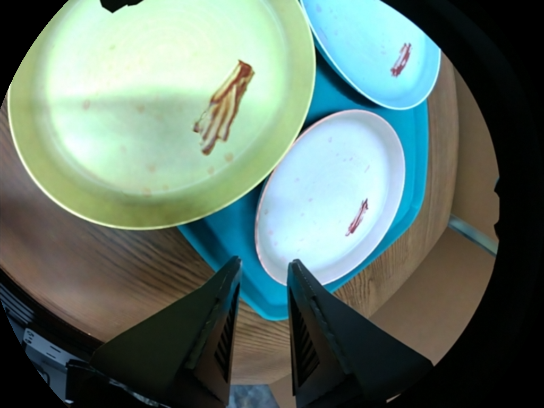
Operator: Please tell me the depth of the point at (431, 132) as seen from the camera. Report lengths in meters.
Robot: 0.232m
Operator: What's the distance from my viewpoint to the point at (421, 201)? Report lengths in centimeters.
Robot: 25.9cm
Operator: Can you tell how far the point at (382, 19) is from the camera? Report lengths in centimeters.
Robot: 11.0cm
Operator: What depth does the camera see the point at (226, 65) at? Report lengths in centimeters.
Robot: 9.7cm
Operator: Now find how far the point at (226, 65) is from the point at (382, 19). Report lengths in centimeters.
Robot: 16.5cm
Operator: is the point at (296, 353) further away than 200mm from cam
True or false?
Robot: false
